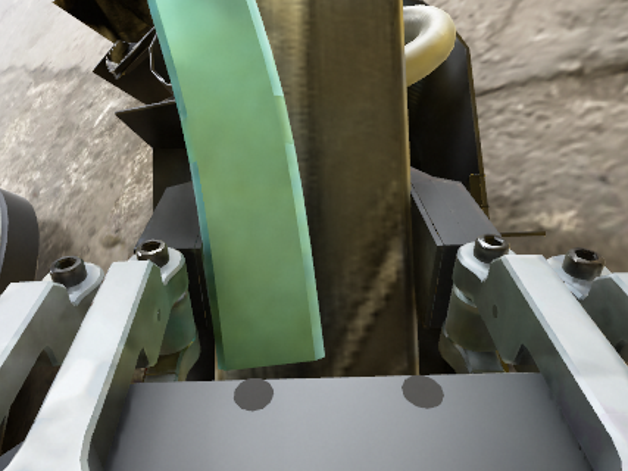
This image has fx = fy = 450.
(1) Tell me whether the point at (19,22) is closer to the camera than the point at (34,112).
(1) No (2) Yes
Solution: (1)
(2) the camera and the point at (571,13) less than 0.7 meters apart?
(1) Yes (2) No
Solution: (1)
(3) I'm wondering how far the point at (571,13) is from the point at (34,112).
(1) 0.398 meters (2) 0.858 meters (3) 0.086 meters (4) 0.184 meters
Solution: (2)
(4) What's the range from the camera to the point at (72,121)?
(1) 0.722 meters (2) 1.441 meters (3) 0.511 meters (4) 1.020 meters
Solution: (1)
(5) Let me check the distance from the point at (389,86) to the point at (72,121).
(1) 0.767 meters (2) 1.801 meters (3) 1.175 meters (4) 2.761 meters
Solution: (1)
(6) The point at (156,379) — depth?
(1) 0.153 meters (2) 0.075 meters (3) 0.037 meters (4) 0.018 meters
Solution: (2)
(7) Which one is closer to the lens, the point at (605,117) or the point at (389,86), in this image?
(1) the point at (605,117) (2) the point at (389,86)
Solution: (2)
